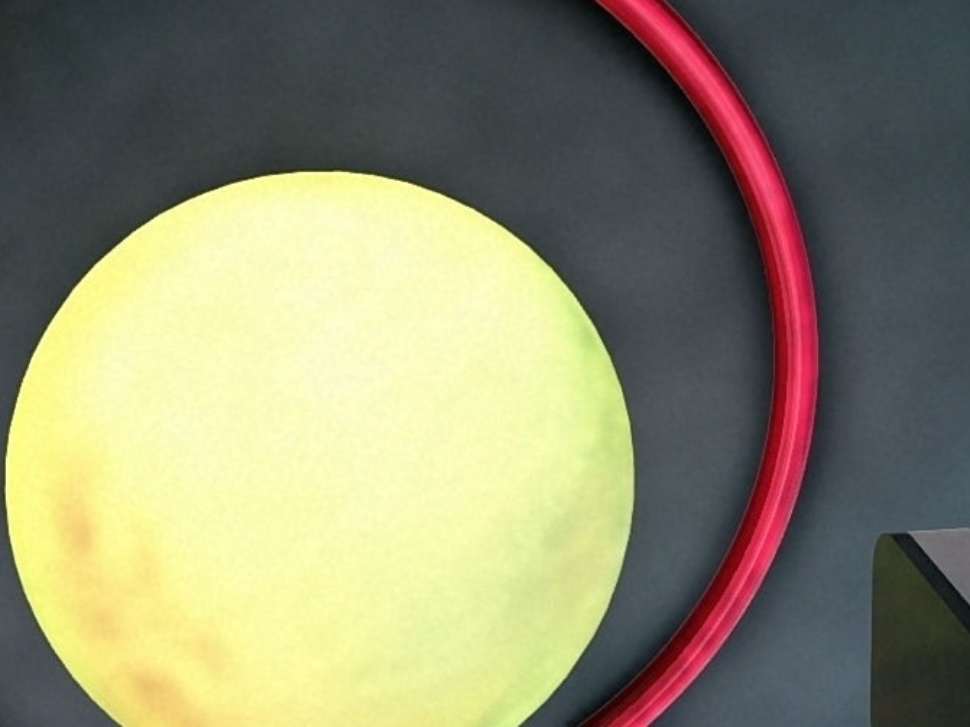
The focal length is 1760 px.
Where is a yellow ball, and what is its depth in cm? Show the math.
Location: (308, 354)
Edge pixels: (7, 449), (632, 449)
Size in pixels = 632 - 7 = 625 px
True size ~ 6.1 cm
Depth = focal length * true size / size in pixels = 1760 * 6.1 / 625 = 17.2 cm
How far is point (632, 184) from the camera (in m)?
0.22
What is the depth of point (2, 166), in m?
0.21
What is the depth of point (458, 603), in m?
0.16
